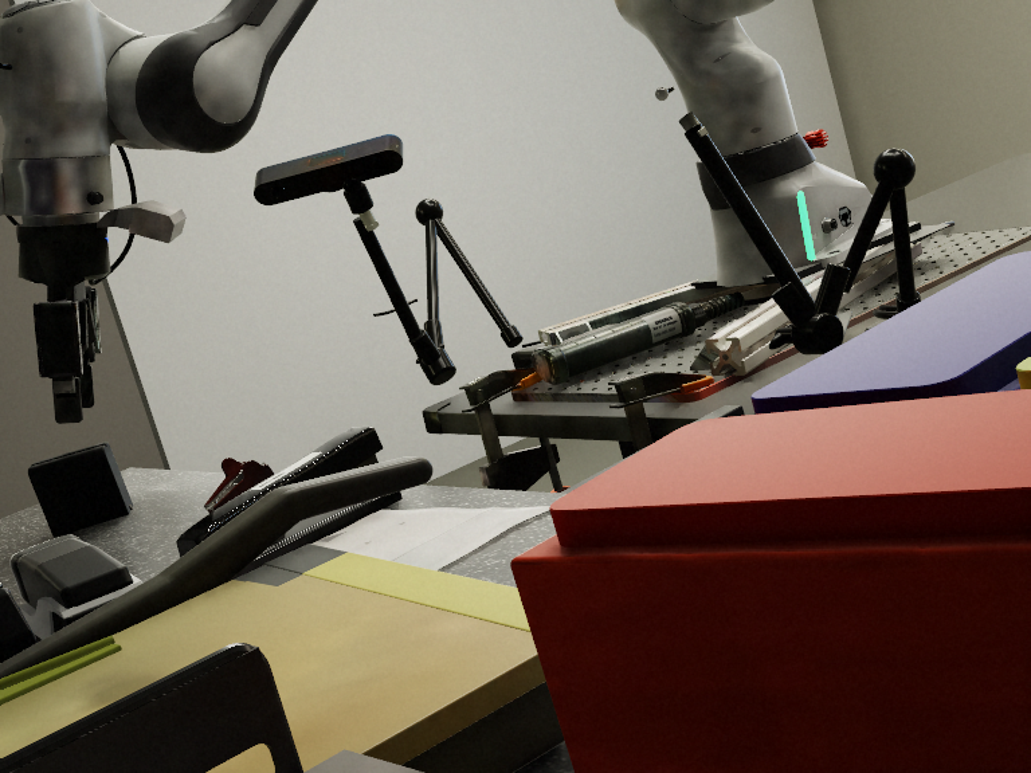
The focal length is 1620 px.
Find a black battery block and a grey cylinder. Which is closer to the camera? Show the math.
Black battery block: at (81, 494), depth ~ 138.2 cm
Grey cylinder: at (667, 321), depth ~ 176.6 cm
Depths: 138.2 < 176.6
Closer to the camera: black battery block
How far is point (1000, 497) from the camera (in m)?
0.351
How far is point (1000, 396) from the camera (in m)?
0.424
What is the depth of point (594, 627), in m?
0.432
